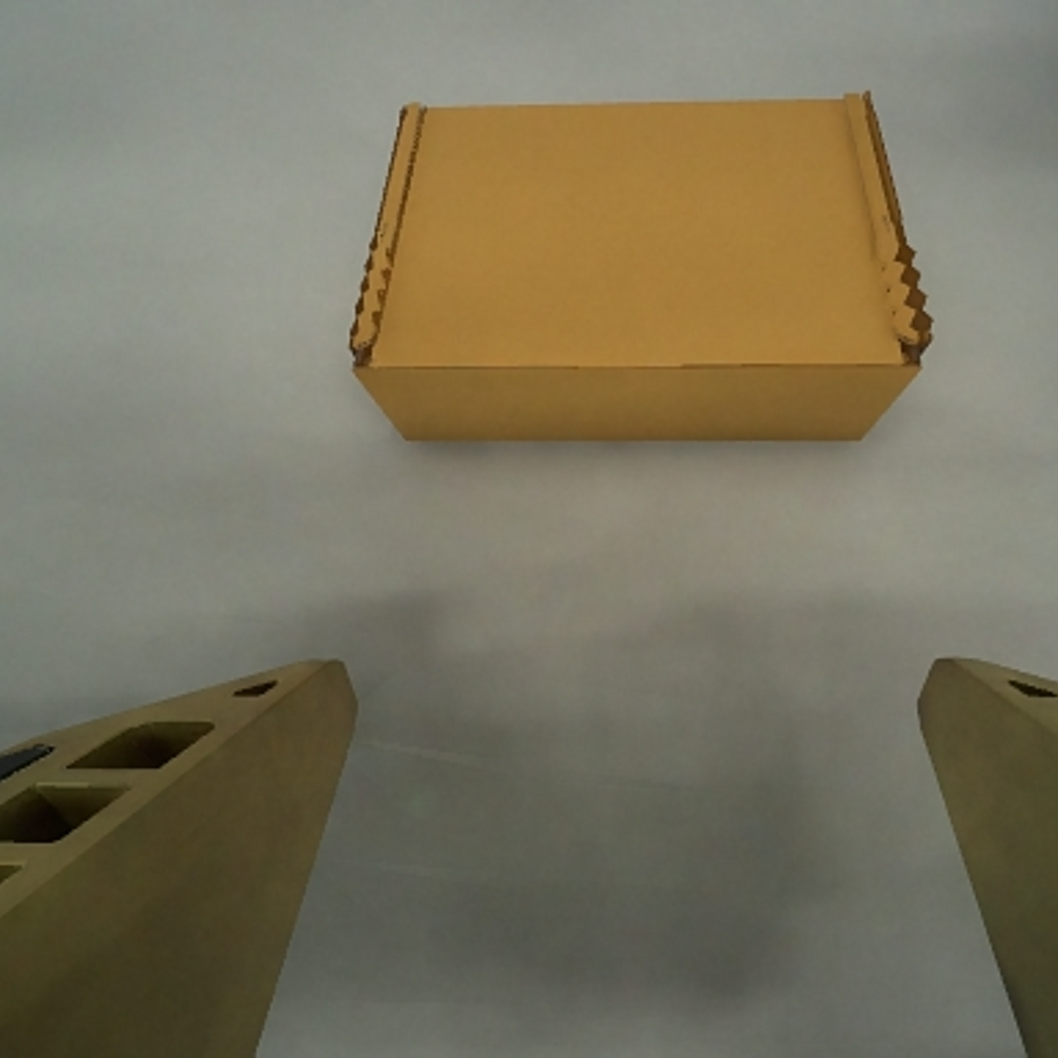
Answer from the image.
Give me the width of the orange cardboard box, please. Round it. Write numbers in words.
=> fifteen centimetres
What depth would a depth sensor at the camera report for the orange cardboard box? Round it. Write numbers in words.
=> fifteen centimetres
